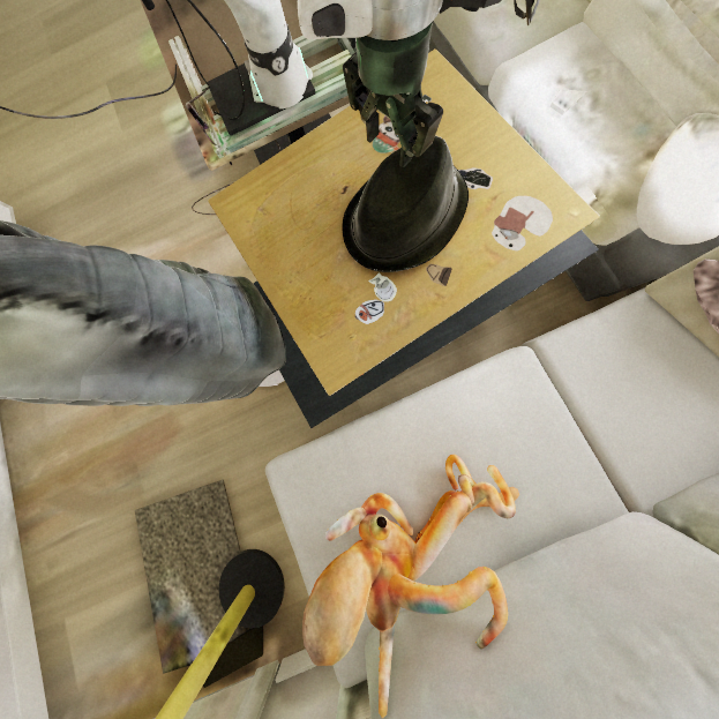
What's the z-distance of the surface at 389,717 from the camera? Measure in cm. It's about 79.2 cm away.
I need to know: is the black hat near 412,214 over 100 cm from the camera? nope
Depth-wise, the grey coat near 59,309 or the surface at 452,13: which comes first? The grey coat near 59,309 sits closer.
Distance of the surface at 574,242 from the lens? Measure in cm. Depth: 105.5 cm.
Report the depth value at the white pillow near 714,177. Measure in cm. Somewhere near 84.6 cm.
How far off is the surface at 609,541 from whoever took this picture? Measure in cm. Looks like 92.1 cm.
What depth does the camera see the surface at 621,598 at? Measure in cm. It's 78.7 cm away.
